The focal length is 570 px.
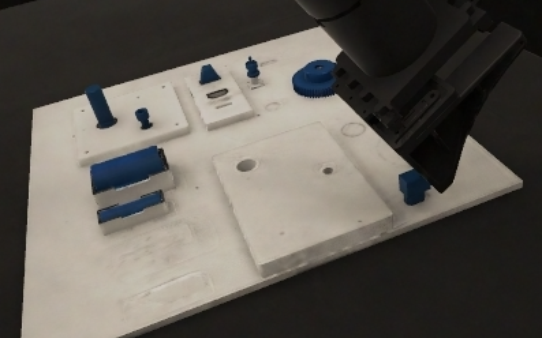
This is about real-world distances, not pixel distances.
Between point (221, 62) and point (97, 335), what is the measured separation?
396 millimetres

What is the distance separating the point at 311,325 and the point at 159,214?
0.174 metres

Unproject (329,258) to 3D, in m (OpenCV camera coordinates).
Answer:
(0.043, 0.065, 0.411)

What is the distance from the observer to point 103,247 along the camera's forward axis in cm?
46.4

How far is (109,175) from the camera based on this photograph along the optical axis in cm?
49.3

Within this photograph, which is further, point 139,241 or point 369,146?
point 369,146

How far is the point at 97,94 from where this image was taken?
1.907 feet

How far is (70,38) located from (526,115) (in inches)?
25.84

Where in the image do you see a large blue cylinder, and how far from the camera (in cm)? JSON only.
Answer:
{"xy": [138, 164], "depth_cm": 49.6}

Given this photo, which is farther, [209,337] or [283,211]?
[283,211]

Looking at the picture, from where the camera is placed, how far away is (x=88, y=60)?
2.588ft

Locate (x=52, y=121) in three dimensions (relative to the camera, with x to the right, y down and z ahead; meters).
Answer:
(-0.241, -0.052, 0.651)

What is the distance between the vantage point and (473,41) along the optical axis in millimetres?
643

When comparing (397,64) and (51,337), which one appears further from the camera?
(51,337)

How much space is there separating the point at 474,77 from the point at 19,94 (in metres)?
0.600

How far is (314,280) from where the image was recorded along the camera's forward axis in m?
0.402

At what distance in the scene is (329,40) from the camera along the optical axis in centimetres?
69.7

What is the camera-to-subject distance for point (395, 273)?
1.287 feet
